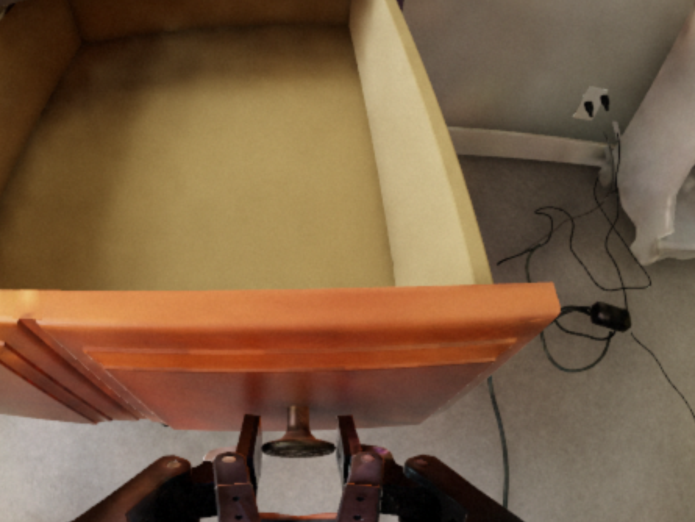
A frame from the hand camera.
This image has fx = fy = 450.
How far away does the drawer located at (183, 282) sit from the point where this was shot? Reply in plain English.
Close to 10.6 in.

Given 7.8 in, is point (146, 389) nearer the camera than that?
Yes.

distance camera point (458, 347)
Reply in plain English.
I'd estimate 5.8 in.

Of point (413, 61) and point (180, 174), which is a longer way from the camera? Reply in plain English.
Point (180, 174) is farther.

Which of these two is further from the camera: point (634, 489), point (375, 244)? Reply in plain English.
Point (634, 489) is further away.

